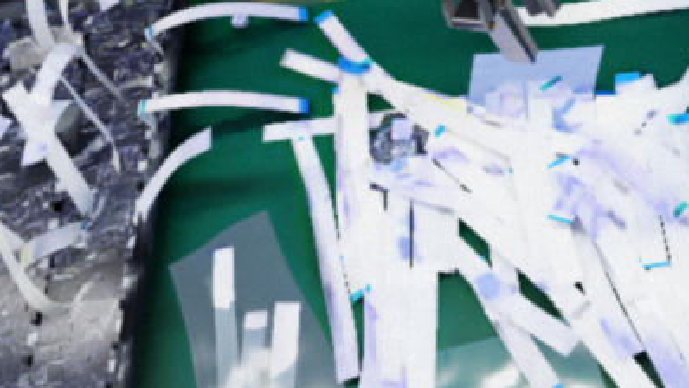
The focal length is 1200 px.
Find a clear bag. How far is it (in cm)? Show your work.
Pixel: (281, 340)
Endpoints: (190, 350), (318, 322)
Size in the image = √((318 − 190)² + (350 − 322)²) = 131 px
Actual size ≈ 9.5 cm
Distance = focal length × actual size ÷ size in the image = 1200 × 9.5 ÷ 131 = 87.0 cm
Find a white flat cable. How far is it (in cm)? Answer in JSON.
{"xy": [461, 127], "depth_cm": 86.1}
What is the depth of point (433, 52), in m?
0.920
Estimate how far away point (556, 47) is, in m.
0.889
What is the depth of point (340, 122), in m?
0.889
